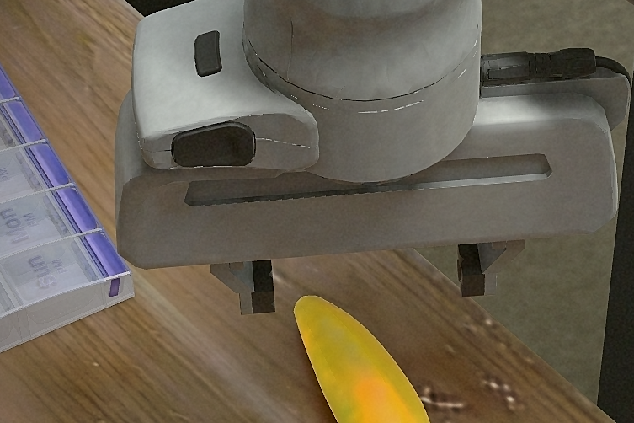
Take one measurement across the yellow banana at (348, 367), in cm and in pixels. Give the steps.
True size ≈ 3.4 cm
Endpoints: (319, 383), (386, 349)
Size in pixels = √((386 − 319)² + (383 − 349)²) = 75 px
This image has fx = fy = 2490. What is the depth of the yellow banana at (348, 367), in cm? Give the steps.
Depth = focal length × true size ÷ size in pixels = 2490 × 3.4 ÷ 75 = 112.9 cm
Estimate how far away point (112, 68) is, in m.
1.278
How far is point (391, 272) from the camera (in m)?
1.193
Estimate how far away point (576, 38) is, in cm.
251.1
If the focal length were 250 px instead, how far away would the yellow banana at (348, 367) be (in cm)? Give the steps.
Depth = focal length × true size ÷ size in pixels = 250 × 3.4 ÷ 75 = 11.3 cm
